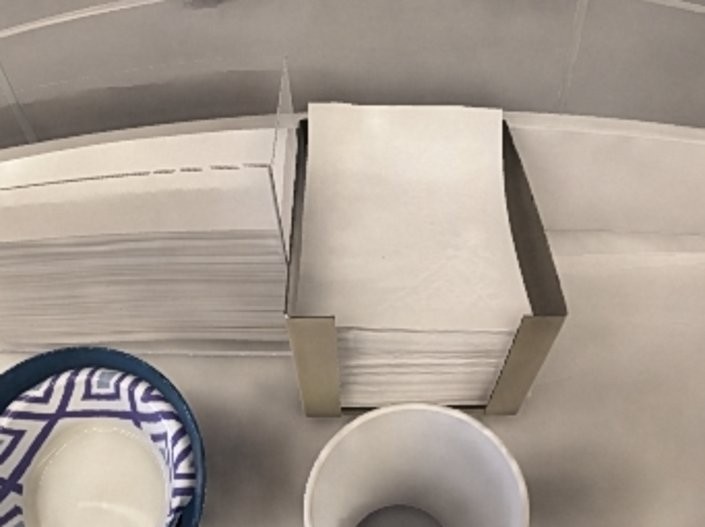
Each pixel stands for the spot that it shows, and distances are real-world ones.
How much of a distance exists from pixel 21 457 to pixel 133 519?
86mm

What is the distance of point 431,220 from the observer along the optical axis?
334mm

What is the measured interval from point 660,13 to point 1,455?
51.2 centimetres

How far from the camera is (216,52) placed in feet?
1.134

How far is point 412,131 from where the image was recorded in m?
0.351

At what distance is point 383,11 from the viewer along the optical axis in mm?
328

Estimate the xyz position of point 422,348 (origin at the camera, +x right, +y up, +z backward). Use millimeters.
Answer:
(37, -44, -291)

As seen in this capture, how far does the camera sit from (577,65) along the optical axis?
0.352m

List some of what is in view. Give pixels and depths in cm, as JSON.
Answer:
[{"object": "cup", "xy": [431, 513], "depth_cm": 29.4}, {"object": "patterned paper bowl", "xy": [83, 484], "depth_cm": 29.6}, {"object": "serviette", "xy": [371, 259], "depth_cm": 31.9}]

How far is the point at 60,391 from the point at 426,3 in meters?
0.330

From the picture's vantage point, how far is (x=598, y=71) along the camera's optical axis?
35.4cm

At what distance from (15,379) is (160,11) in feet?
0.821

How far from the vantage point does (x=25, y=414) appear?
0.295 m

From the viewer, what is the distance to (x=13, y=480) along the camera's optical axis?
0.284 meters

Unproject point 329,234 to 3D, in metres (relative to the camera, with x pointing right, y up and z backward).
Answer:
(-0.013, 0.017, -0.334)
